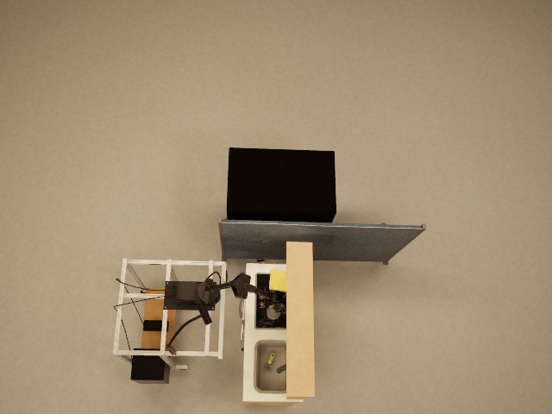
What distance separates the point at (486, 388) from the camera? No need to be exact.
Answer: 11 feet
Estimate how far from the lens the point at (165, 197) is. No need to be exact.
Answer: 12 feet
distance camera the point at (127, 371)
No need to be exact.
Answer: 11 feet
